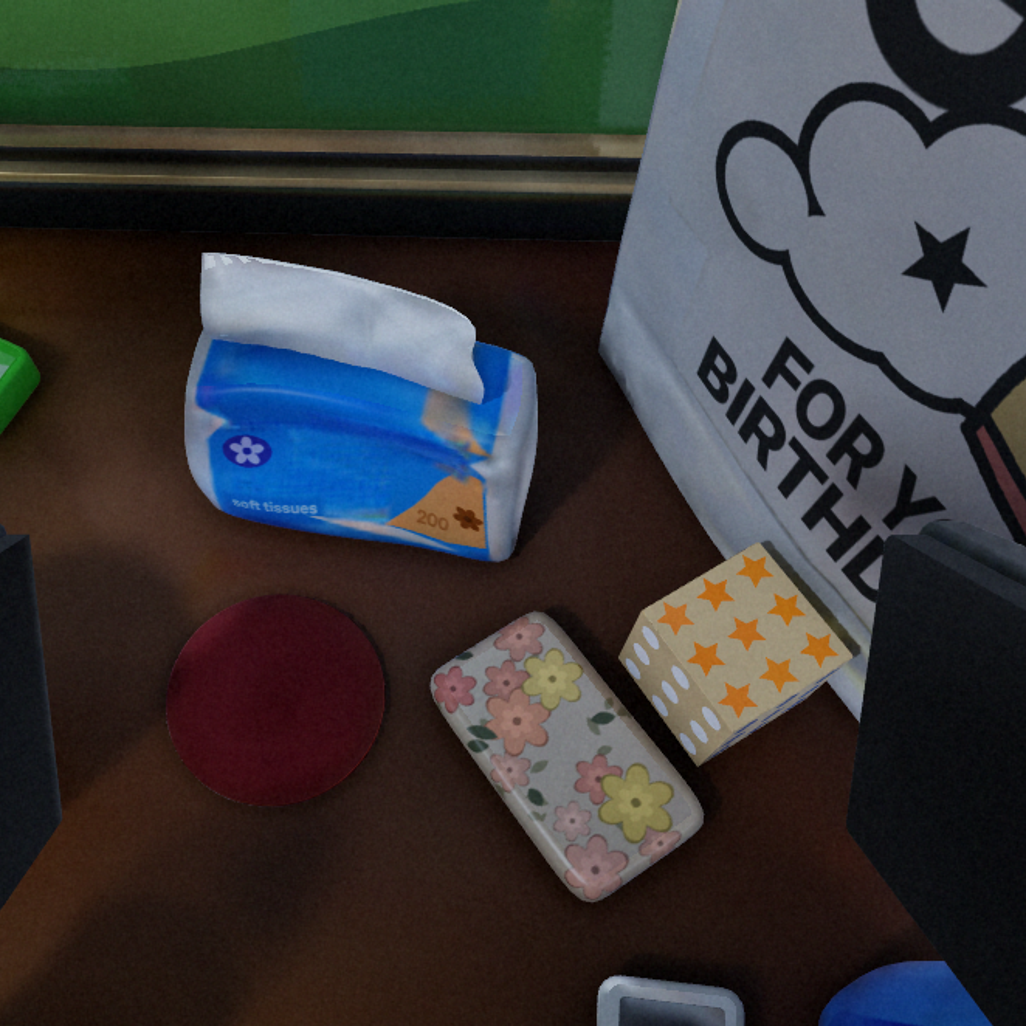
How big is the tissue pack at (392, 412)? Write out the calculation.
True span ≈ 13.7 cm
Edge pixels: (187, 379), (537, 436)
Span in pixels = √((537 − 187)² + (436 − 379)²) = 355 px
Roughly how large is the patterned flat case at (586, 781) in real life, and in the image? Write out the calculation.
True span ≈ 10.7 cm
Edge pixels: (485, 640), (649, 867)
Span in pixels = √((649 − 485)² + (867 − 640)²) = 280 px
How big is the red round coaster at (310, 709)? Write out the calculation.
True span ≈ 9.2 cm
Edge pixels: (165, 700), (385, 700)
Span in pixels = 385 − 165 = 220 px
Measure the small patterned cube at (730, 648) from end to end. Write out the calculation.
True span ≈ 7.3 cm
Edge pixels: (652, 706), (804, 596)
Span in pixels = √((804 − 652)² + (706 − 596)²) = 188 px
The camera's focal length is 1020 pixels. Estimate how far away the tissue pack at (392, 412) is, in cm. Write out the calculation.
Distance from the camera = focal length × true span ÷ span in pixels = 1020 × 13.7 ÷ 355 = 39.4 cm
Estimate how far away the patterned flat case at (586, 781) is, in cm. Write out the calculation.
Distance from the camera = focal length × true span ÷ span in pixels = 1020 × 10.7 ÷ 280 = 39.0 cm
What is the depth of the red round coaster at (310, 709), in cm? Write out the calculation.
Distance from the camera = focal length × true span ÷ span in pixels = 1020 × 9.2 ÷ 220 = 42.7 cm
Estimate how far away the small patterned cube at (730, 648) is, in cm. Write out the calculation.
Distance from the camera = focal length × true span ÷ span in pixels = 1020 × 7.3 ÷ 188 = 39.6 cm
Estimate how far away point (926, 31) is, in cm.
25.2
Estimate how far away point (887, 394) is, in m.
0.320
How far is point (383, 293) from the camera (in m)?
0.368
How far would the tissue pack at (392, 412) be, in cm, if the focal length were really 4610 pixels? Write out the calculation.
Distance from the camera = focal length × true span ÷ span in pixels = 4610 × 13.7 ÷ 355 = 177.9 cm
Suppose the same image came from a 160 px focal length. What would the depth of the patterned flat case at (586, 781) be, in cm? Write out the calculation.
Distance from the camera = focal length × true span ÷ span in pixels = 160 × 10.7 ÷ 280 = 6.1 cm
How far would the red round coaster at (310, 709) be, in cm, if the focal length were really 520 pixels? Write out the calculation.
Distance from the camera = focal length × true span ÷ span in pixels = 520 × 9.2 ÷ 220 = 21.7 cm
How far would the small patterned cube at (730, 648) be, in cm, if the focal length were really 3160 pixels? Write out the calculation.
Distance from the camera = focal length × true span ÷ span in pixels = 3160 × 7.3 ÷ 188 = 122.7 cm
